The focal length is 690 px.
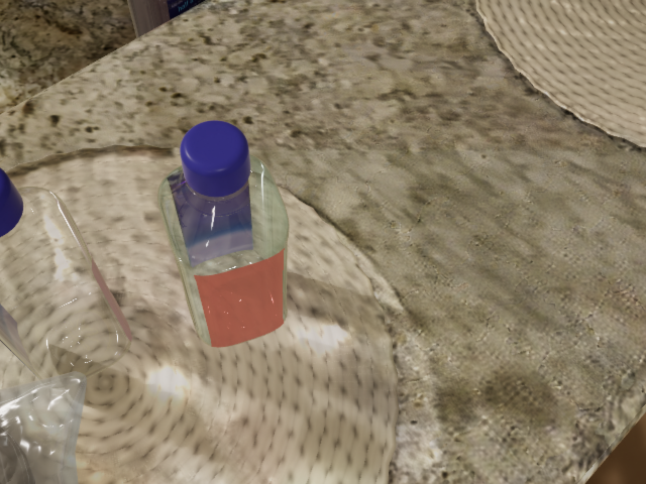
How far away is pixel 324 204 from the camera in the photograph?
512mm

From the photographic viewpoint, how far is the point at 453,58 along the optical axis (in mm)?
588

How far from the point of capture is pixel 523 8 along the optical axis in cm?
61.7

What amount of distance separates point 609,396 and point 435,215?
0.17 meters

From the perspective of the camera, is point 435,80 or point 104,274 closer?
point 104,274

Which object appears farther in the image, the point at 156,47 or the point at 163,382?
the point at 156,47

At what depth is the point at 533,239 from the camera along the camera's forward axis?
0.51 metres

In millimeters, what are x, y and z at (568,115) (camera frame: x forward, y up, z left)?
(566, 104, -203)

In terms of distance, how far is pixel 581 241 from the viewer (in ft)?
1.67

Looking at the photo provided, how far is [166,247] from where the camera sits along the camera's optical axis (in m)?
0.48

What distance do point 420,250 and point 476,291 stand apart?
1.95 inches

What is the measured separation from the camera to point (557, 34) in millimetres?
603

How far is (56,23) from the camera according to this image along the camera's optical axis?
0.74 metres

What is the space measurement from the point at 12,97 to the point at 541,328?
546 millimetres

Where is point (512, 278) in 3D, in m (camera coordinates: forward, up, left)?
(0.490, -0.026, -0.135)

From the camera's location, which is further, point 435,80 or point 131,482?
point 435,80

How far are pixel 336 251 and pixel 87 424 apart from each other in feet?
0.65
